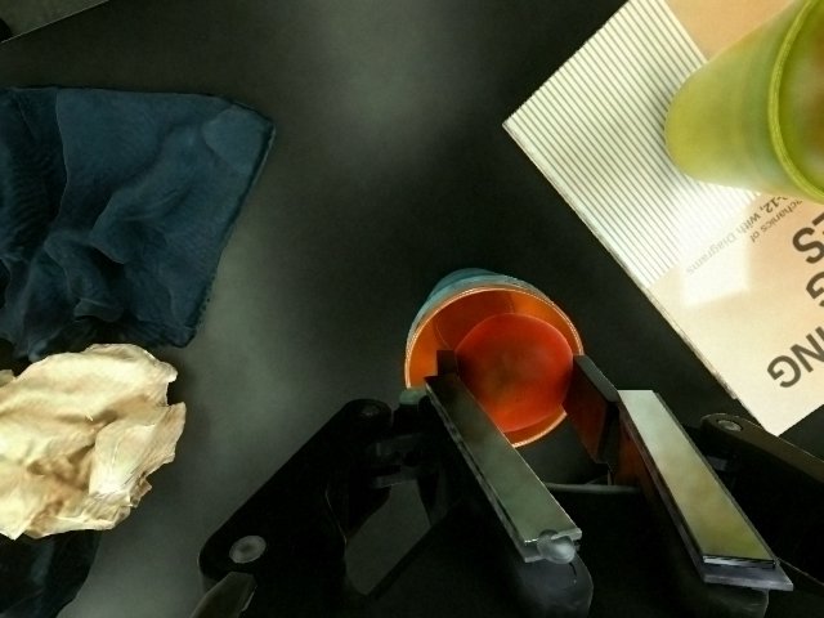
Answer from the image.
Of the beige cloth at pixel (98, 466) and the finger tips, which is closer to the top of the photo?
the finger tips
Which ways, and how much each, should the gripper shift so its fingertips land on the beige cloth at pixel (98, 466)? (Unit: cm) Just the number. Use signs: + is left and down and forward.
[+22, +8, +5]
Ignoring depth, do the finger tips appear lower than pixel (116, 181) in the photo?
yes
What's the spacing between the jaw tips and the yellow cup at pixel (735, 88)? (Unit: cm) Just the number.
13
